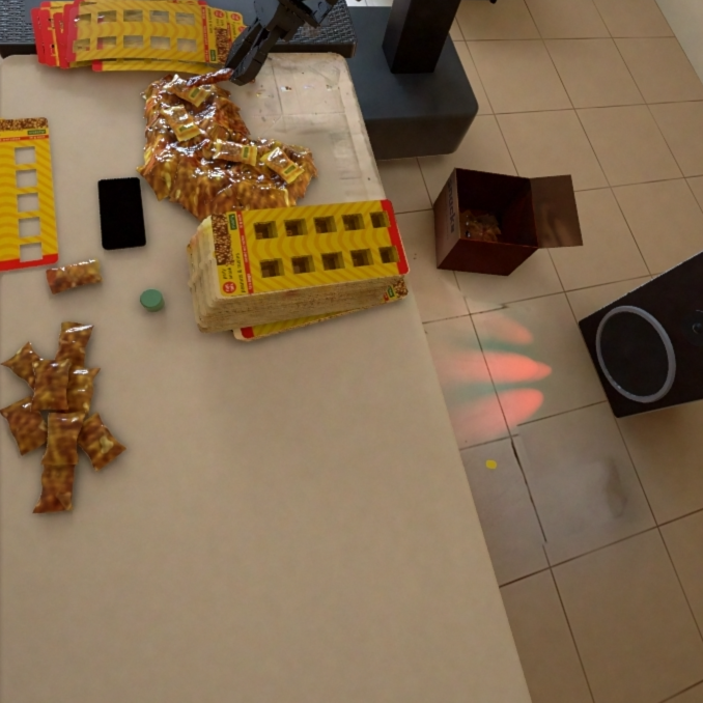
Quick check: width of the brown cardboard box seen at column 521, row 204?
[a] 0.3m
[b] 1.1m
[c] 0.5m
[c]
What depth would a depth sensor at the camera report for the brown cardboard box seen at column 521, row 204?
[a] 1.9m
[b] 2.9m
[a]
